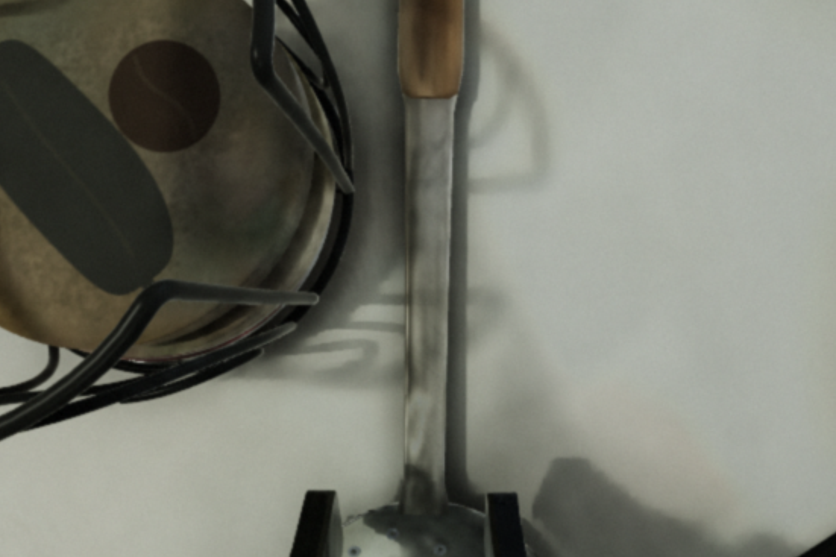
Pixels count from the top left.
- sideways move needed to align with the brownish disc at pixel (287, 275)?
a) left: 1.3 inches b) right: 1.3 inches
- a) left: 1.3 inches
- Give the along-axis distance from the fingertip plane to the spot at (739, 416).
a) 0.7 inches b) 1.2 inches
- b) 1.2 inches
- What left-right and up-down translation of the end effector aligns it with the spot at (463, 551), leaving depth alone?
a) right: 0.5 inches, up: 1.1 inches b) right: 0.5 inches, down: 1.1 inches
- b) right: 0.5 inches, down: 1.1 inches
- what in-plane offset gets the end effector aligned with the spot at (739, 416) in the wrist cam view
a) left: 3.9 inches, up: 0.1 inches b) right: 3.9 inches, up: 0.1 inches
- b) right: 3.9 inches, up: 0.1 inches
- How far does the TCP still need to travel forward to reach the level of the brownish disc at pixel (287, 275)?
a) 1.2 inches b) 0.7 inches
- a) 1.2 inches
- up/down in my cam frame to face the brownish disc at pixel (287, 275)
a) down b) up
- b) up
